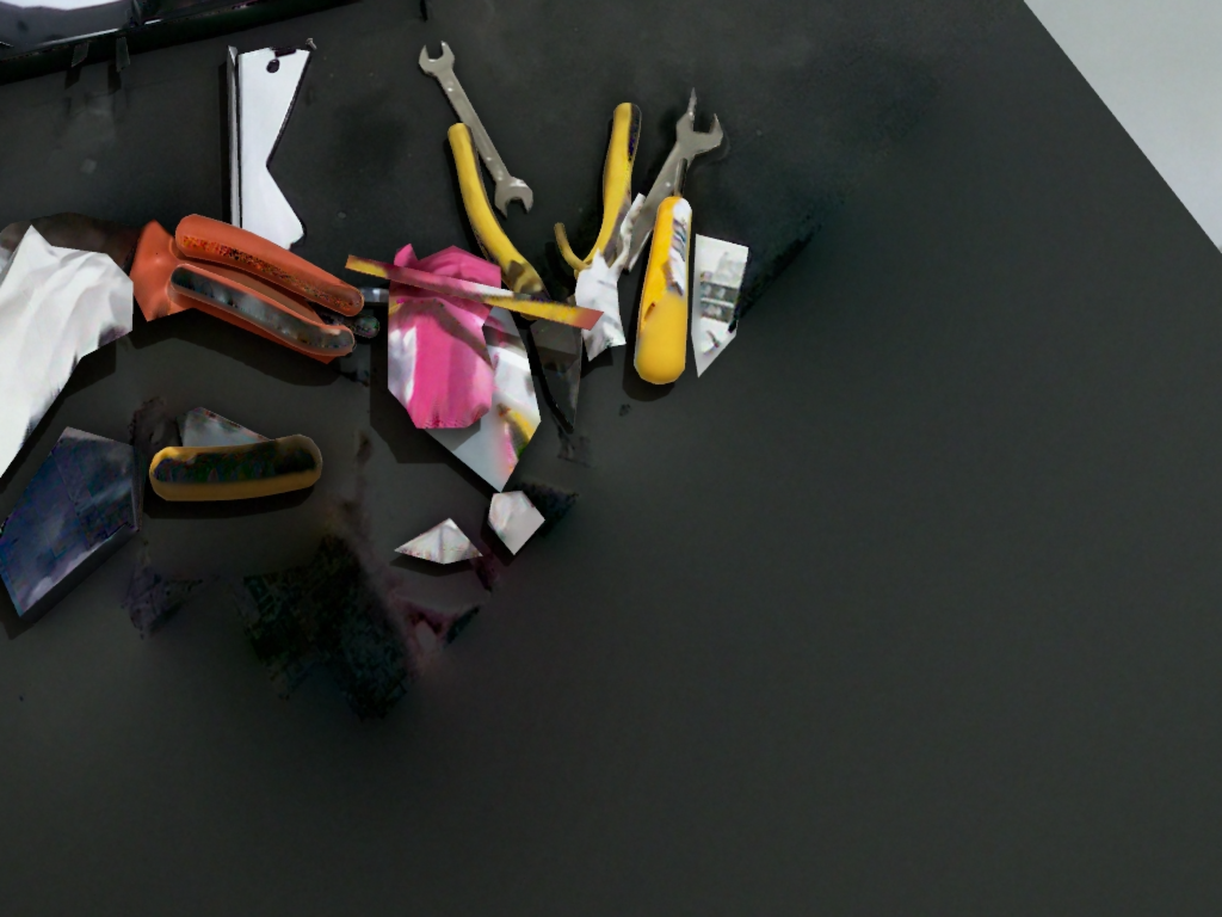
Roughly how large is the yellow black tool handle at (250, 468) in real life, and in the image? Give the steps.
Real size ≈ 9.3 cm
Edges: (150, 478), (322, 461)
Size in the image = √((322 − 150)² + (478 − 461)²) = 173 px
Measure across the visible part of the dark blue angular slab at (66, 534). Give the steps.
Real size ≈ 10.5 cm
Edges: (16, 610), (126, 444)
Size in the image = √((126 − 16)² + (610 − 444)²) = 199 px
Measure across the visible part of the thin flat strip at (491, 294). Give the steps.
Real size ≈ 14.0 cm
Edges: (348, 259), (596, 321)
Size in the image = √((596 − 348)² + (321 − 259)²) = 256 px
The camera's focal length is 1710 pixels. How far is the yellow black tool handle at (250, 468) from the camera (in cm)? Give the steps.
Distance from the camera = focal length × real size ÷ size in the image = 1710 × 9.3 ÷ 173 = 91.9 cm
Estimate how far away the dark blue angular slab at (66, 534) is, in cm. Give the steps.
Distance from the camera = focal length × real size ÷ size in the image = 1710 × 10.5 ÷ 199 = 90.2 cm
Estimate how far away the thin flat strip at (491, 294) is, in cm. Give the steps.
Distance from the camera = focal length × real size ÷ size in the image = 1710 × 14.0 ÷ 256 = 93.5 cm
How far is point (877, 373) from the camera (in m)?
0.943
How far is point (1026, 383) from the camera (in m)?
0.937
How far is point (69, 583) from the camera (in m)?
0.925
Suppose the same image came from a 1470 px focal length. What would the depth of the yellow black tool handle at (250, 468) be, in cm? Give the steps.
Distance from the camera = focal length × real size ÷ size in the image = 1470 × 9.3 ÷ 173 = 79.0 cm
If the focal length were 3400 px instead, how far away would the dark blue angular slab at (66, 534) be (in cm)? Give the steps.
Distance from the camera = focal length × real size ÷ size in the image = 3400 × 10.5 ÷ 199 = 179.4 cm
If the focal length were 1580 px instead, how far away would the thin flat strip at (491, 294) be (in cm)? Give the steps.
Distance from the camera = focal length × real size ÷ size in the image = 1580 × 14.0 ÷ 256 = 86.4 cm
